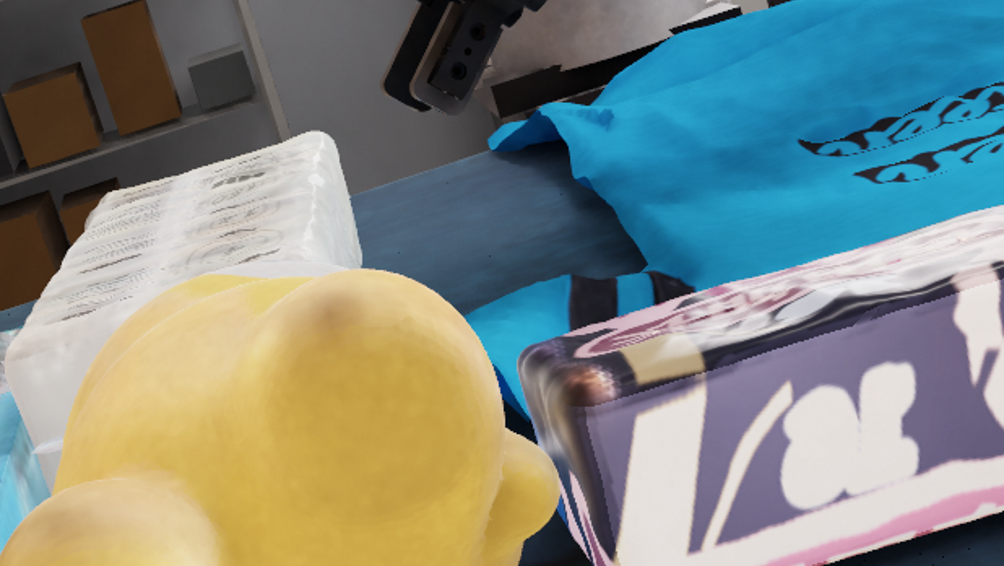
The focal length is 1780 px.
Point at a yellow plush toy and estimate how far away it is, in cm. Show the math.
Pixel: (332, 488)
Endpoints: (58, 469), (555, 469)
Apparent size = 555 - 58 = 497 px
Real size ~ 10.5 cm
Distance from the camera = focal length * real size / apparent size = 1780 * 10.5 / 497 = 37.6 cm
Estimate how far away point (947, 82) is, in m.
0.806
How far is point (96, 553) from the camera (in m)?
0.335
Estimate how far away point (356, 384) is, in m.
0.342
